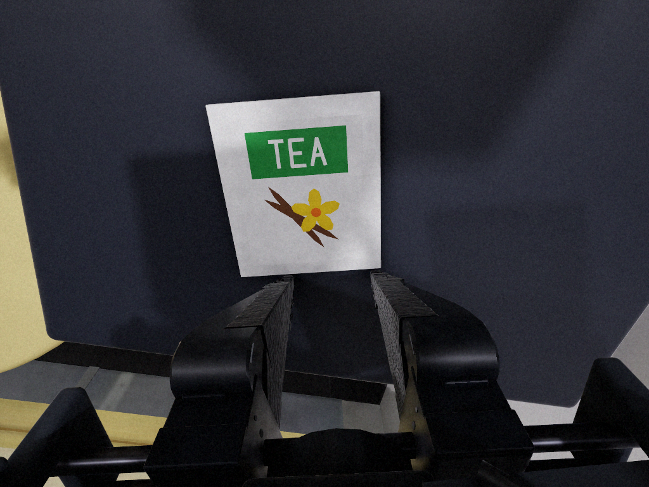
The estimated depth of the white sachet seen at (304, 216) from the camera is 15.8 cm.
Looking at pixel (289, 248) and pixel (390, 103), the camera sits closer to pixel (390, 103).
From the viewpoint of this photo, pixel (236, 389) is 8.7 cm away.
